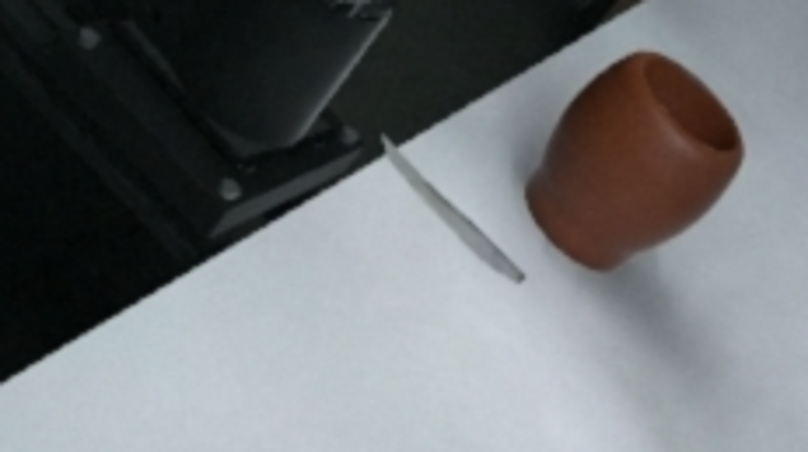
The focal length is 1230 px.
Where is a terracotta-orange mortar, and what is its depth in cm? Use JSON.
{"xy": [676, 155], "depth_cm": 67.4}
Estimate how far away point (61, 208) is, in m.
1.226
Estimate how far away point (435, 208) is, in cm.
68.2
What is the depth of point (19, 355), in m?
1.160
